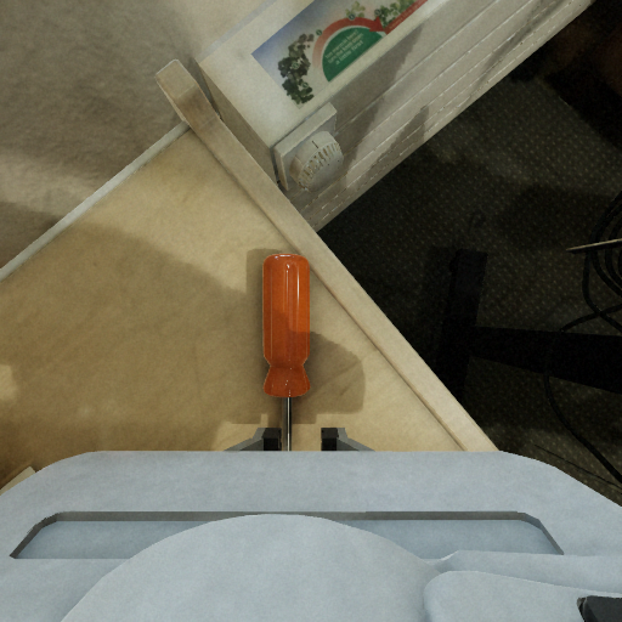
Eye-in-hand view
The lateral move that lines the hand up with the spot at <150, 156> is 109 millimetres left.
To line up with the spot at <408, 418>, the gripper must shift right.
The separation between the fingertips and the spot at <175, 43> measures 372 millimetres.
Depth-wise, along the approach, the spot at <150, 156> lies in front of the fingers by 20 millimetres.
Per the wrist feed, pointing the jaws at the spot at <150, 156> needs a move up.
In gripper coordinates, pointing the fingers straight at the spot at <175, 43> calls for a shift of 125 millimetres left and 340 millimetres up.
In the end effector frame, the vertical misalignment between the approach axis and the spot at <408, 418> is 4 millimetres up.
